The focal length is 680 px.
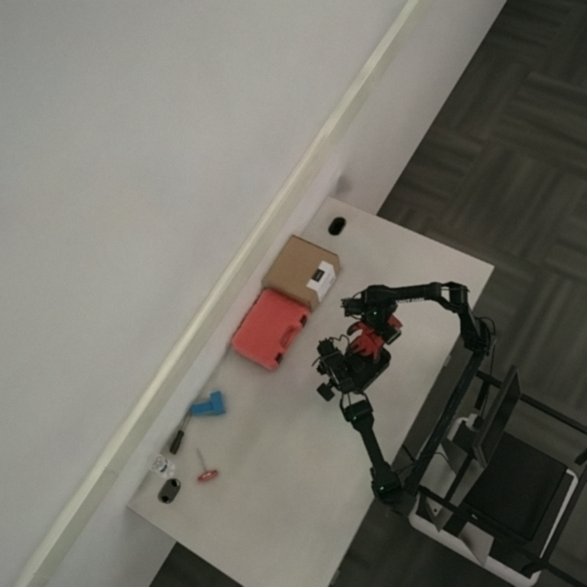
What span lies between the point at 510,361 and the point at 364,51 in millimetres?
1642

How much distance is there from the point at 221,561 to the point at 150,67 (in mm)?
1671

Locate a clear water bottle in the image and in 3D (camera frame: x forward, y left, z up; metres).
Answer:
(160,466), at (2.409, 0.473, -0.614)

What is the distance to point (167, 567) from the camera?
3.122 metres

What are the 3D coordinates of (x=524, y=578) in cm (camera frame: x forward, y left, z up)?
(269.2, -91.5, -112.7)

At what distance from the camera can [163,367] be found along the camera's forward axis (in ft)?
7.515

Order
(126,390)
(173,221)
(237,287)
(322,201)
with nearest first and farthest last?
(173,221)
(126,390)
(237,287)
(322,201)

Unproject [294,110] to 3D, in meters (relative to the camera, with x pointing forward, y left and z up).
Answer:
(2.377, -0.004, 0.640)

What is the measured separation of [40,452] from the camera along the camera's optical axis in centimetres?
188.2

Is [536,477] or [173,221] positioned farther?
[536,477]

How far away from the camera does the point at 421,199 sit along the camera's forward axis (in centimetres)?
381.2

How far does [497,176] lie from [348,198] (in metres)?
1.041

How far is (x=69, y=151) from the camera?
149.5cm

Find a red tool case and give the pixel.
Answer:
(281, 312)

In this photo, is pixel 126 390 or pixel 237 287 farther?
pixel 237 287

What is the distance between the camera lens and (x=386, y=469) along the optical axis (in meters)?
2.084

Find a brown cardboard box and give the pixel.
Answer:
(312,267)

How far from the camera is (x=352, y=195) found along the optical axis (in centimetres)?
331.5

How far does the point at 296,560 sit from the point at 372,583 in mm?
784

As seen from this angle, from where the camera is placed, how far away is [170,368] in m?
2.286
